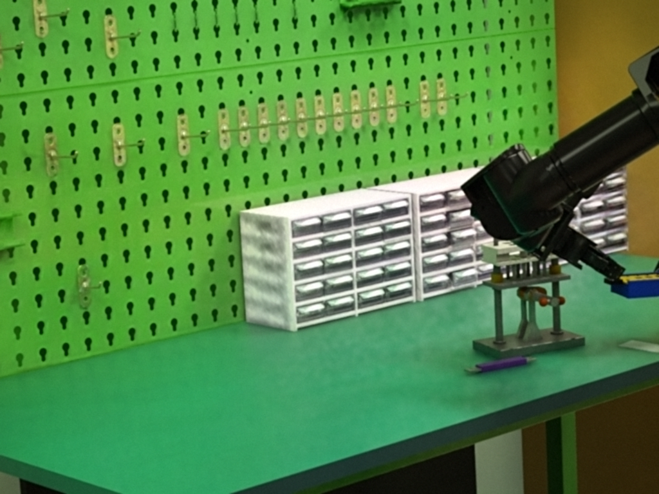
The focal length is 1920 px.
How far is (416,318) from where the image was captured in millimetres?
3740

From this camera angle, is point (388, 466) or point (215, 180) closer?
point (388, 466)

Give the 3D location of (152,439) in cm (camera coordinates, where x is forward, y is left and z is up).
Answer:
(297.9, 27.6, -30.0)

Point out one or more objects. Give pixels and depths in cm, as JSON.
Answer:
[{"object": "purple bar", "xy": [487, 365], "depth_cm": 328.6}, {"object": "white drawer cabinet", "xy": [330, 256], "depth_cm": 372.9}, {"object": "cylindrical handle", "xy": [542, 302], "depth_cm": 333.8}, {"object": "pin plate", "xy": [519, 279], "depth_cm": 341.3}, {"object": "blue tray", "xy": [650, 287], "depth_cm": 334.7}]

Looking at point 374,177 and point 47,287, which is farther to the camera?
point 374,177

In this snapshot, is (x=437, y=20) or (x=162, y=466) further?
(x=437, y=20)

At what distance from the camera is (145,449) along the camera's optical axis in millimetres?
2927

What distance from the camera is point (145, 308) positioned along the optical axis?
11.918 feet

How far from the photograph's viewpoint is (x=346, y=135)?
3935 millimetres

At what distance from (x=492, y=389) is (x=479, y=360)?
0.206 metres

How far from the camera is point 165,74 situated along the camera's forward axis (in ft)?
11.845

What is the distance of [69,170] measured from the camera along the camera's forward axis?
3485 millimetres

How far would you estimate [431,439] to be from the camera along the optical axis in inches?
115.92

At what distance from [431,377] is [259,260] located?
588 mm

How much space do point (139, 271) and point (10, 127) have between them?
400 mm

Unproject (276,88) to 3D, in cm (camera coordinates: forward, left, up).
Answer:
(379.6, 10.5, 31.4)

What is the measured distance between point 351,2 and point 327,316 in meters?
0.655

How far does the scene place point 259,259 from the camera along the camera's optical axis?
3730 mm
